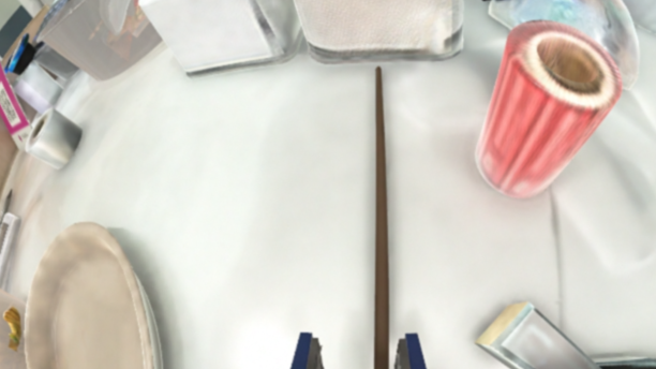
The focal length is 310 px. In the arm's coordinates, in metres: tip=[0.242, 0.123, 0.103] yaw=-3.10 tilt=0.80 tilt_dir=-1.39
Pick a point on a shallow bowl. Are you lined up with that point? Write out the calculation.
Shallow bowl: at (106, 331)
Where the gripper would land if it went straight down: (374, 348)
Offset right in the picture: about -0.197 m
Offset up in the picture: about -0.017 m (as if seen from straight overhead; perspective puts the point's pixel above the landing spot)
Picture right, in the arm's axes = (cos(yaw), sin(yaw)) = (cos(-3.10), sin(-3.10)) = (-0.999, -0.042)
Picture up, in the arm's axes = (-sin(yaw), cos(yaw)) = (0.042, -0.999)
Move = offset right * picture right + offset up * picture up = -0.197 * (-0.999, -0.042) + (-0.017) * (0.042, -0.999) = (0.196, 0.025) m
Goal = tip + move = (0.242, 0.123) + (0.196, 0.025) = (0.438, 0.148) m
Distance to move = sqrt(0.196^2 + 0.025^2) = 0.198 m
Lined up (within 0.02 m)? 0.198 >= 0.02, so no
